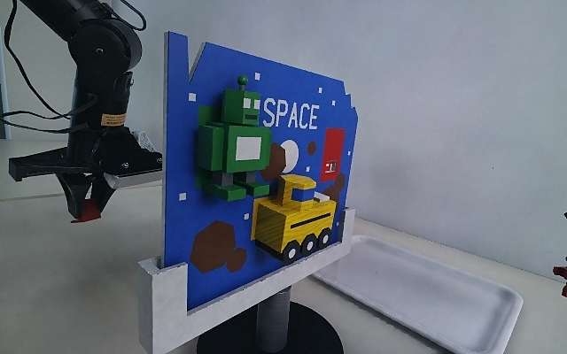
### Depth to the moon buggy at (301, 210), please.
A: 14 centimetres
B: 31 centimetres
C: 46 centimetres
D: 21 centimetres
D

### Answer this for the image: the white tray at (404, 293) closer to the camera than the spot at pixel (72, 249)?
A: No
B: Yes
B

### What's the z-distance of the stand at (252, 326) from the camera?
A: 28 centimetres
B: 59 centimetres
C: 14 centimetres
A

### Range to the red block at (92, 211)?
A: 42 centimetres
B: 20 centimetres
A

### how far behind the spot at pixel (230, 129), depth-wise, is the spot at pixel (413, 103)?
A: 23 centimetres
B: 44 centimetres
B

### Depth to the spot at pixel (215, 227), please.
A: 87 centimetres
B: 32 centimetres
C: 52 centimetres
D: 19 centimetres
D

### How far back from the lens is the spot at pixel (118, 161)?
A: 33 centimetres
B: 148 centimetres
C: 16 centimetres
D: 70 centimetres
A

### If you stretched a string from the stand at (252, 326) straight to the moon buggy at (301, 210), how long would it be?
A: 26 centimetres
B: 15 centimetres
B

